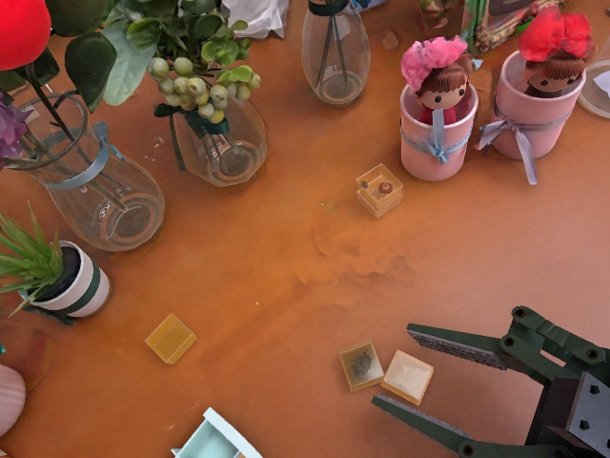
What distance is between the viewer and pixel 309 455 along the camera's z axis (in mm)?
327

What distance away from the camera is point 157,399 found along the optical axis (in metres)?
0.365

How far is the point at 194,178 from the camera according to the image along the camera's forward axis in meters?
0.470

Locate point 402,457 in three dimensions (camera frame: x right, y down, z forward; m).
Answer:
(0.070, 0.164, 0.316)

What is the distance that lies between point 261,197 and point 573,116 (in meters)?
0.319

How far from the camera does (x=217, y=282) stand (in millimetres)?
407

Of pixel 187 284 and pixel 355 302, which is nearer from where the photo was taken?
pixel 355 302

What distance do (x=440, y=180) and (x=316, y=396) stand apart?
227mm

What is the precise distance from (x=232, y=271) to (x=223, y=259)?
1.6 cm

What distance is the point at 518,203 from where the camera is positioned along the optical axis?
39.6cm

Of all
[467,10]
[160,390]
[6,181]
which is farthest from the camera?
[6,181]

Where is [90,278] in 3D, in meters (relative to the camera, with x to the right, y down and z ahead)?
(-0.187, 0.043, 0.387)

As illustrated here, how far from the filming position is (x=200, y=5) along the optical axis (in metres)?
0.256

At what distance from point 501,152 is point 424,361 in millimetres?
217

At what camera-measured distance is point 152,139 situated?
0.508m

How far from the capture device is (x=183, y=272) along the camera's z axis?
41.8 centimetres

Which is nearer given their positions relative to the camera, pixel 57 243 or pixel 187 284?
pixel 57 243
